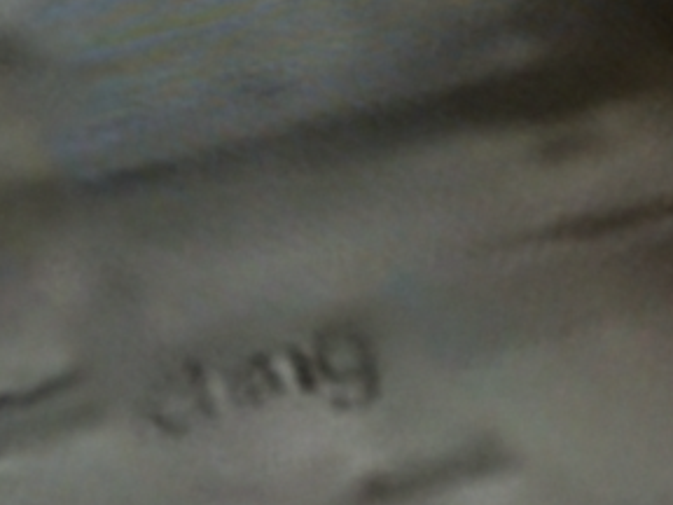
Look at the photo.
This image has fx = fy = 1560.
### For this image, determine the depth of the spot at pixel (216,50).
0.812m

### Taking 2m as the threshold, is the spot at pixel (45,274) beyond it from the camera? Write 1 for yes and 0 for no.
0

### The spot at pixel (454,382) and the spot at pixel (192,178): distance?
0.167m

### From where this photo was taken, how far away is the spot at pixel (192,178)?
0.790m

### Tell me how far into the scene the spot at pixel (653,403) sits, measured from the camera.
0.810m

